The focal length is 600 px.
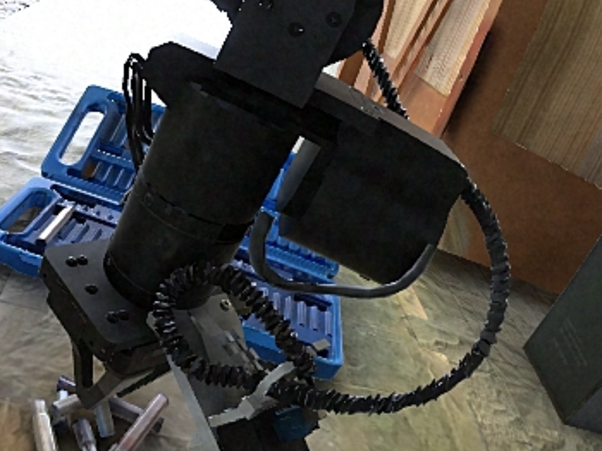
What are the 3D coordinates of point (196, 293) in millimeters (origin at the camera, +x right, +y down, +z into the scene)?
(-48, 31, 270)

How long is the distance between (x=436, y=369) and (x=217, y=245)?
1.276 ft

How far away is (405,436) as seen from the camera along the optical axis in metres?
0.47

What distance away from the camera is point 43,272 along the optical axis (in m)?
0.26

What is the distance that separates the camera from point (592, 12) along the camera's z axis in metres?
0.65

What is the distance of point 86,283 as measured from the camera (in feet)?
0.85

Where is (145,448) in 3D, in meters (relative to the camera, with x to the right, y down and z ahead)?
(-0.096, 0.140, 0.348)

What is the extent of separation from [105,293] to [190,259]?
0.04 meters

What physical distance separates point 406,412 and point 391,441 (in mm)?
46

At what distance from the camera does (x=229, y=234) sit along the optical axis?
0.877 ft

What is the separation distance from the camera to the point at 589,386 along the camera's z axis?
579mm

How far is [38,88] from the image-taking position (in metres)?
0.84

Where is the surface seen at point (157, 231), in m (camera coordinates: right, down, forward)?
(-0.061, 0.002, 0.248)

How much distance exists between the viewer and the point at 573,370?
61.0 cm

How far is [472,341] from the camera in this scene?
2.184ft
